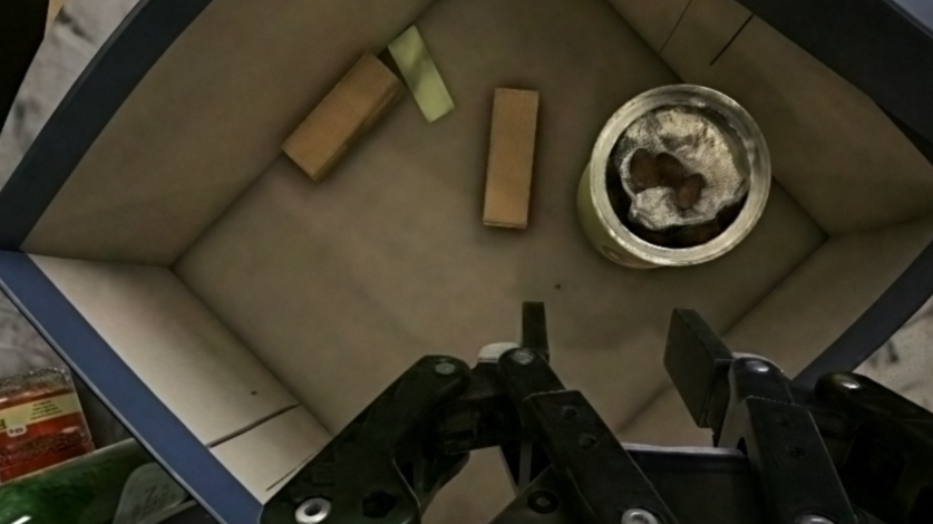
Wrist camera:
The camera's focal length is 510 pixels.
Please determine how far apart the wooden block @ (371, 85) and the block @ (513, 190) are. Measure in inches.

3.9 inches

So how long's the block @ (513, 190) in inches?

3.0 inches

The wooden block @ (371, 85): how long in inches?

3.0 inches

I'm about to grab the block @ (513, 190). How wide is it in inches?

1.0 inches

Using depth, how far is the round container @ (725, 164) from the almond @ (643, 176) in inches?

1.7 inches

